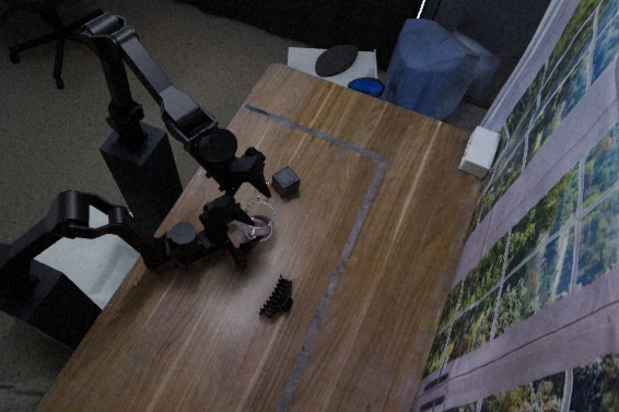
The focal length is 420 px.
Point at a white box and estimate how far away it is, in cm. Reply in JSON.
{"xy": [471, 164], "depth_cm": 116.8}
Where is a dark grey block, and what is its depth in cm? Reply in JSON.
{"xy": [281, 179], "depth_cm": 111.0}
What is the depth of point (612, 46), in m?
0.658
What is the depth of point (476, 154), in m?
1.173
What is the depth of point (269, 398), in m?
0.929
